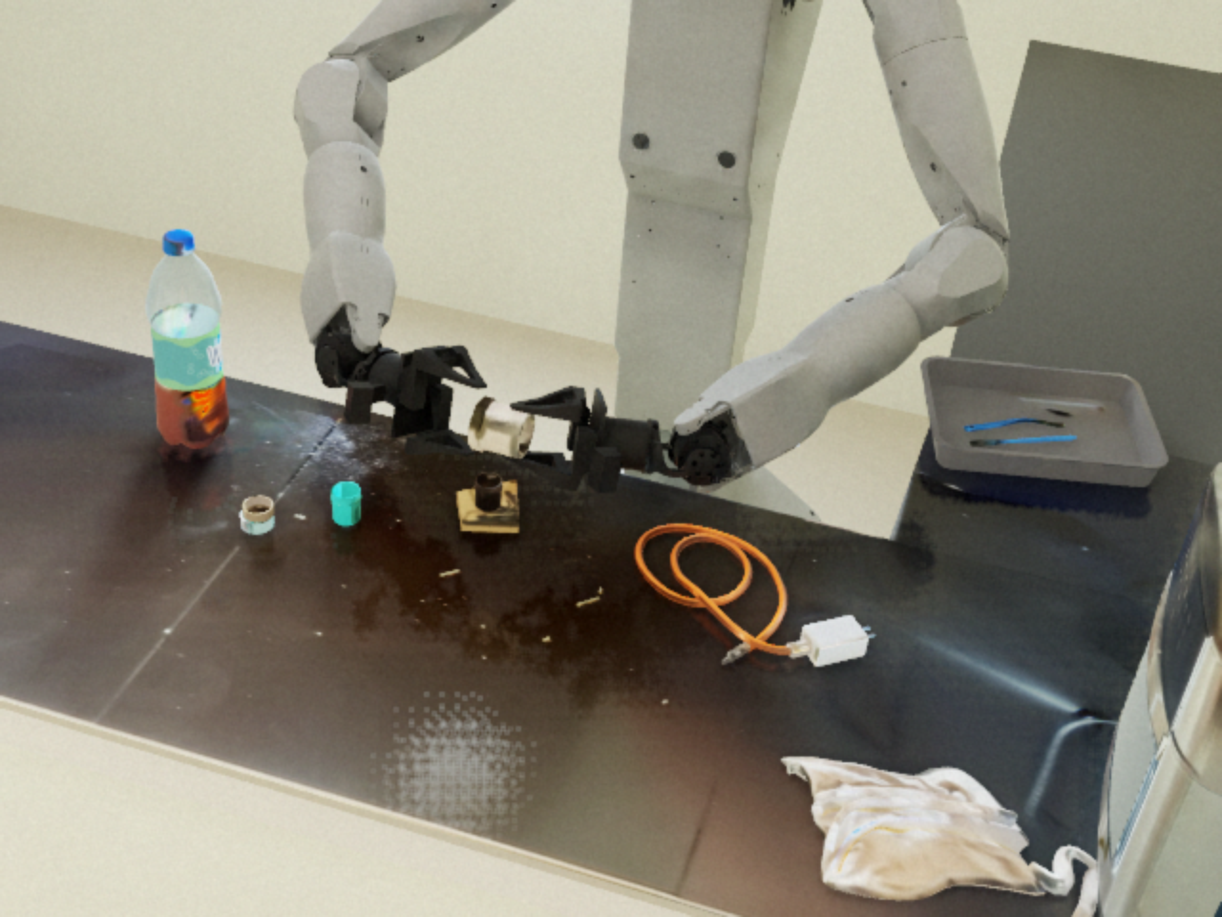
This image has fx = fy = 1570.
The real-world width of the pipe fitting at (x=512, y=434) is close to 0.05 metres.
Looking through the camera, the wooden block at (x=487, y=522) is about 1.84 metres away.
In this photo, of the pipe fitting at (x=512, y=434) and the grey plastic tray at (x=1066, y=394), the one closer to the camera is the pipe fitting.
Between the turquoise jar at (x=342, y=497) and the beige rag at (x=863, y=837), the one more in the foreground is the beige rag.
